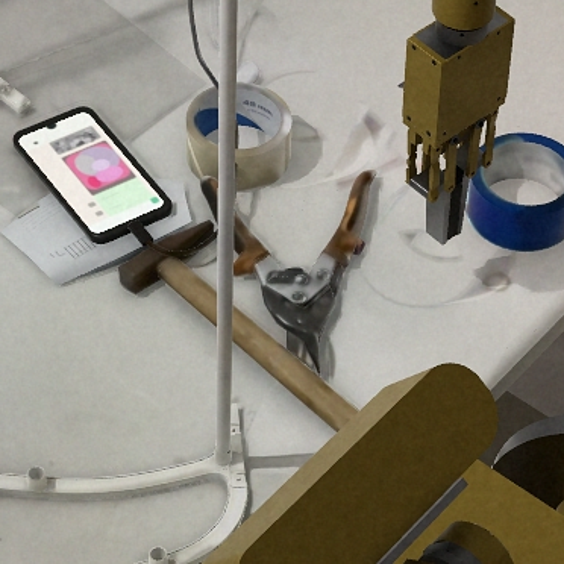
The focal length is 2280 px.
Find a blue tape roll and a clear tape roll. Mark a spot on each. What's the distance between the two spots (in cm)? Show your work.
Blue tape roll: at (510, 159), depth ≈ 210.1 cm
Clear tape roll: at (260, 111), depth ≈ 211.7 cm
Offset across the image ≈ 23.6 cm
Depth offset = 211.7 − 210.1 = 1.6 cm
Distance = √(offset across the image² + depth offset²) = √(23.6² + 1.6²) = 23.7 cm
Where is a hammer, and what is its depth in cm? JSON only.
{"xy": [252, 338], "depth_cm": 193.7}
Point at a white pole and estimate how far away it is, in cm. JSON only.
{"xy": [228, 31], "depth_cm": 151.7}
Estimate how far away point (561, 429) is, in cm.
122.5
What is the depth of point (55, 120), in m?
2.102
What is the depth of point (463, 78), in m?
1.813
